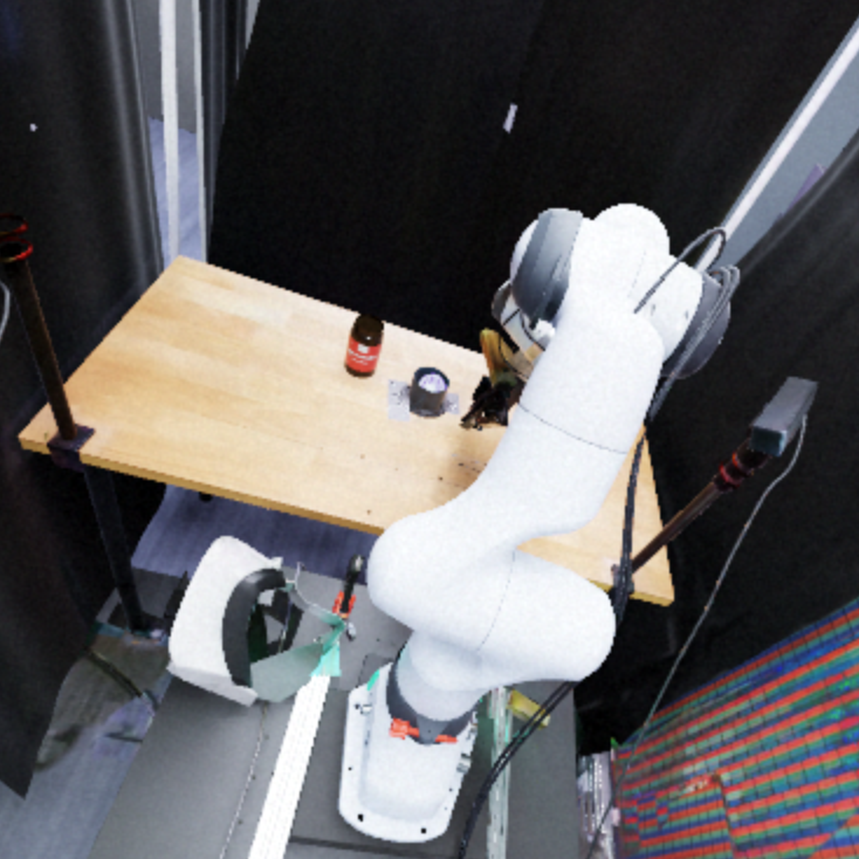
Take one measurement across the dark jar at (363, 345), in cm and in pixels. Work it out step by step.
Actual size ≈ 13.8 cm
Opposite edges: (358, 377), (370, 314)
Size in the image = √((370 − 358)² + (377 − 314)²) = 64 px
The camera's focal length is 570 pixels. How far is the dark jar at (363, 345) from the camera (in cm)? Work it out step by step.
Distance from the camera = focal length × actual size / size in the image = 570 × 13.8 / 64 = 122.9 cm
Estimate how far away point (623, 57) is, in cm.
119.4
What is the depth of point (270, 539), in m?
1.870
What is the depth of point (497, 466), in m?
0.506
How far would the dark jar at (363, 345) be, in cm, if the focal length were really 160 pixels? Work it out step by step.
Distance from the camera = focal length × actual size / size in the image = 160 × 13.8 / 64 = 34.5 cm
